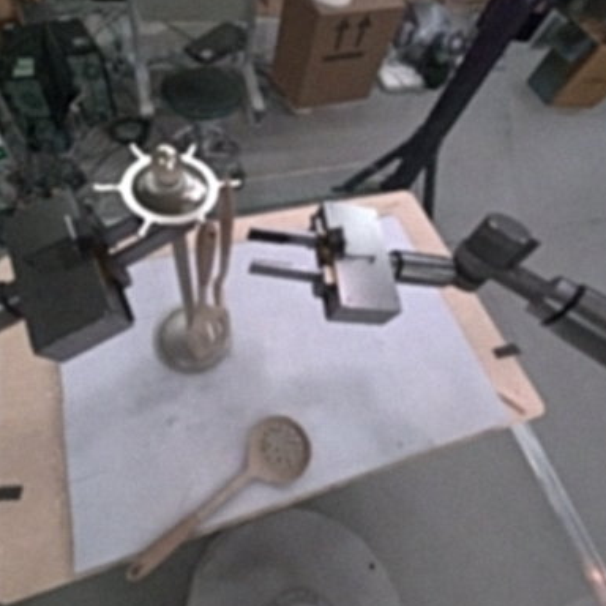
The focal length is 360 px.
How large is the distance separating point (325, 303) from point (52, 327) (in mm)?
303

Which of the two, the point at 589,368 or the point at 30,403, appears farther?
the point at 589,368

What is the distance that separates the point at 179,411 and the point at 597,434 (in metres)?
1.626

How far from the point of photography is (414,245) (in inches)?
36.58

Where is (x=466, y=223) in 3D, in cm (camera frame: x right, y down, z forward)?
(76.7, -39.7, 190.4)

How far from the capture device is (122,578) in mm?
945

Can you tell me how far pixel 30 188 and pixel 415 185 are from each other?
1823mm

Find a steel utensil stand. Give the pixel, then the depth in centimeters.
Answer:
(187, 185), 31.9 centimeters

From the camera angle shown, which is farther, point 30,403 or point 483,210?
point 483,210

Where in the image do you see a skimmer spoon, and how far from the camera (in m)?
(258,461), 0.592 m

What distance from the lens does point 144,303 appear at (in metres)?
0.667

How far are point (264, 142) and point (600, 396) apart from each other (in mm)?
1836

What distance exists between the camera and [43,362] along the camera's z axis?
0.590m

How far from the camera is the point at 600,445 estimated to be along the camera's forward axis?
1.521 m

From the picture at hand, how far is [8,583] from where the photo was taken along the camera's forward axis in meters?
0.455

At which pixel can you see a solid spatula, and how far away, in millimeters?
(226, 246), 426 millimeters

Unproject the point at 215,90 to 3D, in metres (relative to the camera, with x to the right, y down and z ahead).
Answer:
(-0.343, -0.795, 1.287)

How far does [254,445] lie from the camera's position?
1.962ft

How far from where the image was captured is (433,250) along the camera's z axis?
0.936 metres

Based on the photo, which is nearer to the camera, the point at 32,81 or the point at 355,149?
the point at 32,81
